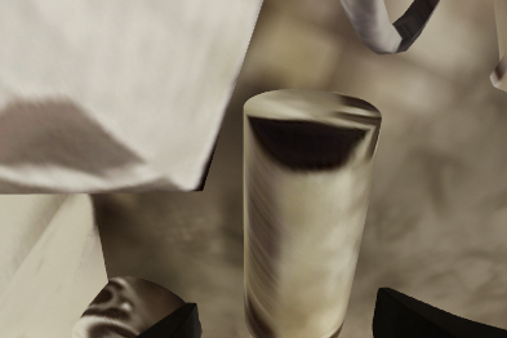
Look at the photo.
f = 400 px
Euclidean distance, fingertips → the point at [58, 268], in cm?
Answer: About 8 centimeters
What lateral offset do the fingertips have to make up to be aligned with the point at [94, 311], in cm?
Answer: 7 centimeters left
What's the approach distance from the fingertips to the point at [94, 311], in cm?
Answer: About 3 centimeters
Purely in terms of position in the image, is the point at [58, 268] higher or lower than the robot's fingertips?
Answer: Higher
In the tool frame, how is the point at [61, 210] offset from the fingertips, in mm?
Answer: 68 millimeters left, 22 millimeters up and 18 millimeters forward
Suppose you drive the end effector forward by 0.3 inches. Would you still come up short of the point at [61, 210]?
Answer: Yes
